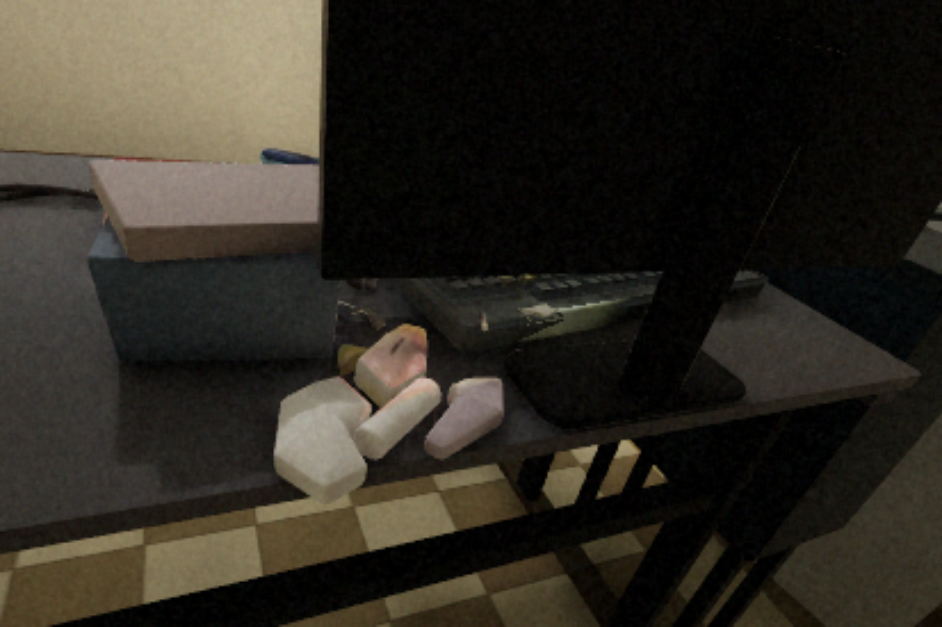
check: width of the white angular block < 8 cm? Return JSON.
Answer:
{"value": true}
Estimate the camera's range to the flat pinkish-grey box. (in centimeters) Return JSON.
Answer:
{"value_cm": 34.4}
